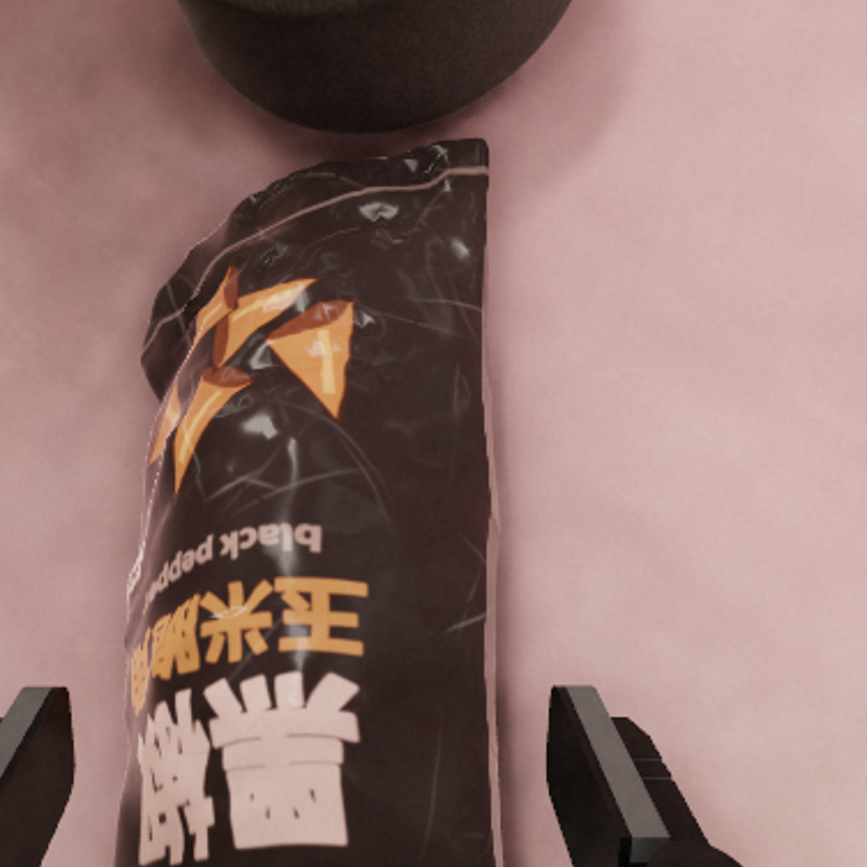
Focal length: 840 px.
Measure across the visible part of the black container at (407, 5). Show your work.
Real span ~ 8.1 cm
Opposite edges: (178, 5), (569, 5)
Span in pixels = 569 - 178 = 391 px
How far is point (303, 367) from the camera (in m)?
0.16
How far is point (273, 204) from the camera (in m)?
0.19
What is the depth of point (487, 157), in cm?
18.7
